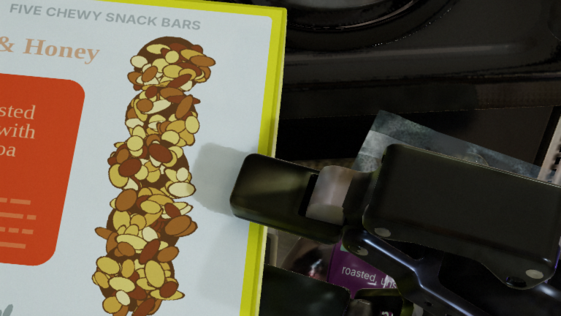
nearer the camera, pixel (13,69) or pixel (450,77) = pixel (13,69)
d(pixel (62,290), pixel (380,178)) (centimeters) = 11.1
pixel (13,69) ↔ pixel (435,310) distance (centimeters) = 17.2
pixel (172,251) distance to camera (centimeters) = 44.4
